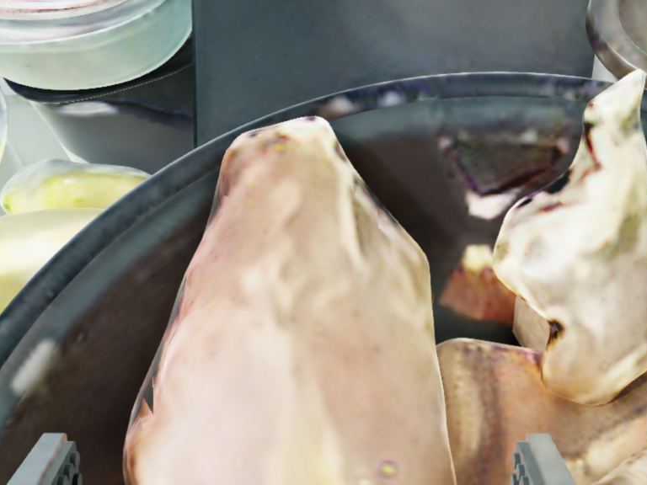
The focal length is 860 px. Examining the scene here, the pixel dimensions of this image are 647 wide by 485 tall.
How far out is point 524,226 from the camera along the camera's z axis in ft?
0.748

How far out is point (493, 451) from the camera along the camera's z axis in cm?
21.4

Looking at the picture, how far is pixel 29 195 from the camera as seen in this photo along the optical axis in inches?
41.34

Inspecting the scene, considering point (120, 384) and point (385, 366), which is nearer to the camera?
point (385, 366)

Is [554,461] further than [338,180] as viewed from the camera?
No

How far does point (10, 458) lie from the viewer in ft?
0.674

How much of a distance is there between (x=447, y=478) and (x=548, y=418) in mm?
53

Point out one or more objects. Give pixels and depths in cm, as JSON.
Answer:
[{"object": "meat wing", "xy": [618, 275], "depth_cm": 21.9}]

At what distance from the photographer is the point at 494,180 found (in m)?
0.259

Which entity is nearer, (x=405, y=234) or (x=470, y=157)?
(x=405, y=234)

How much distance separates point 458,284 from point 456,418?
6.3 cm

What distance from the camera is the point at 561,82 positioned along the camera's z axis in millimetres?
247

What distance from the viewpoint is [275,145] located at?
222mm

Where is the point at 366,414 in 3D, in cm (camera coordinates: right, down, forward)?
(0.9, 3.5, 17.7)

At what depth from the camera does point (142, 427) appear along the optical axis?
180 mm

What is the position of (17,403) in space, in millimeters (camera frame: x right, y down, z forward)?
(-73, 39, 207)

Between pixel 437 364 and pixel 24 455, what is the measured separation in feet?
0.334

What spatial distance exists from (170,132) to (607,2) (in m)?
0.829
